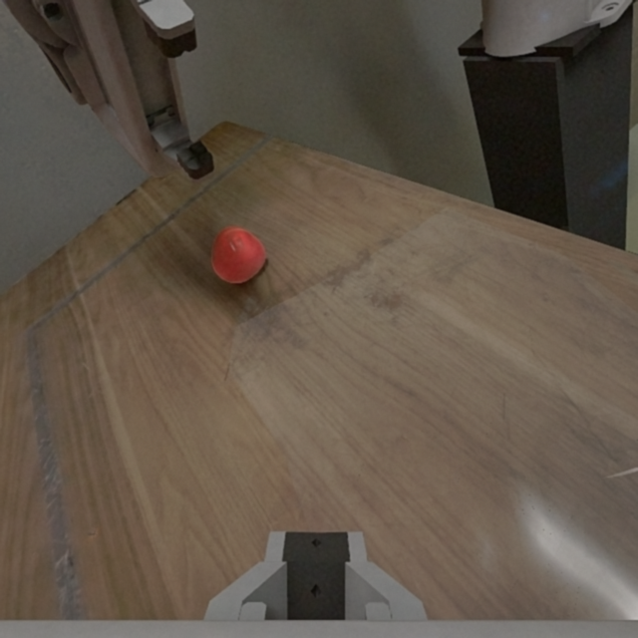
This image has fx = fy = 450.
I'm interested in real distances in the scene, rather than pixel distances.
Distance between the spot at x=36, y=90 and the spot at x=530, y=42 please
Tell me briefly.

Estimated: 74.8 cm.

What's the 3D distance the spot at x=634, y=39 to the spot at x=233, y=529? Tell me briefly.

Around 185.3 cm.

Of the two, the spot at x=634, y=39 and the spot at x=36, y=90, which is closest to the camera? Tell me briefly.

Going with the spot at x=36, y=90.

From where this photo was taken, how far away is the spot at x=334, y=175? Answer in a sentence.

That's 57.2 cm.

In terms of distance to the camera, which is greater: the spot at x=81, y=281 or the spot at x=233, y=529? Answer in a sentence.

The farther one is the spot at x=81, y=281.

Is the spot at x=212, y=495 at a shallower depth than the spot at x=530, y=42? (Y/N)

Y

